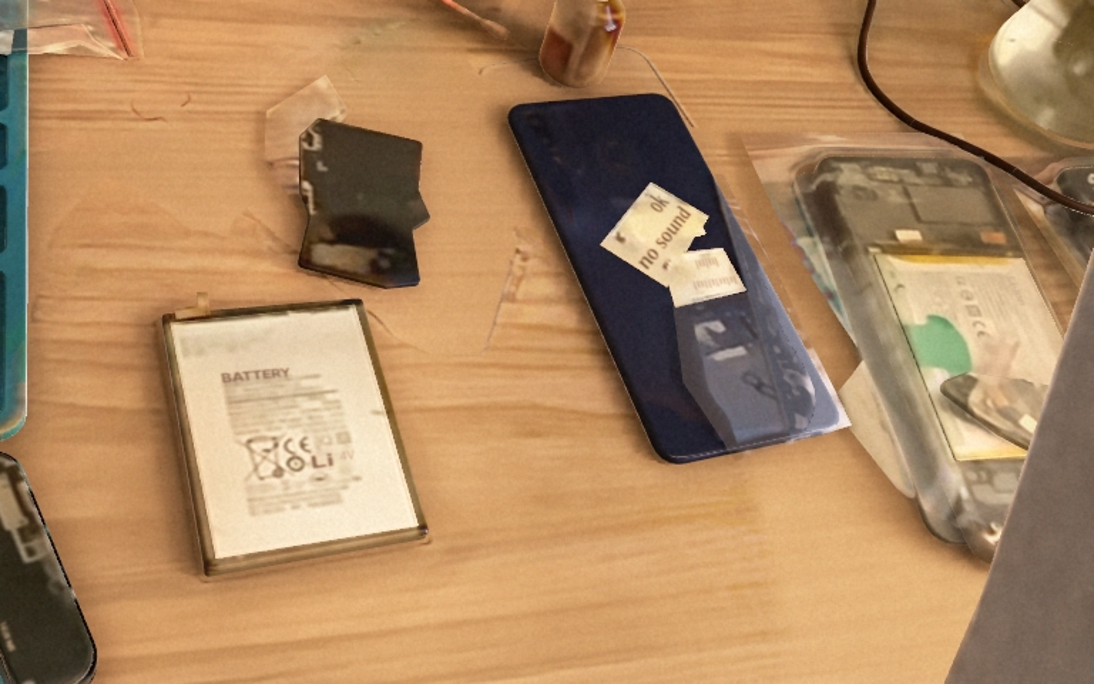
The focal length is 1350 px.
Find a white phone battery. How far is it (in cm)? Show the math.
Position in the image: (269, 385)
Edges: (181, 438), (391, 401)
Size in pixels = √((391 - 181)² + (438 - 401)²) = 213 px
Actual size ≈ 6.1 cm
Distance = focal length × actual size / size in pixels = 1350 × 6.1 / 213 = 38.7 cm
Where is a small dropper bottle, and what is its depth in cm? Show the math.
Position in the image: (591, 29)
Edges: (547, 29), (613, 49)
Size in pixels = √((613 - 547)² + (49 - 29)²) = 69 px
Actual size ≈ 2.6 cm
Distance = focal length × actual size / size in pixels = 1350 × 2.6 / 69 = 50.9 cm
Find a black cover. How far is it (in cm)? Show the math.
Position in the image: (373, 194)
Edges: (303, 203), (425, 204)
Size in pixels = √((425 - 303)² + (204 - 203)²) = 122 px
Actual size ≈ 4.1 cm
Distance = focal length × actual size / size in pixels = 1350 × 4.1 / 122 = 45.4 cm
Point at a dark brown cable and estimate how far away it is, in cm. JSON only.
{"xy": [868, 20], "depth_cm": 57.0}
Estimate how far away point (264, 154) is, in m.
0.449
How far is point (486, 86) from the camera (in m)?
0.497
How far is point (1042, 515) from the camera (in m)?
0.170
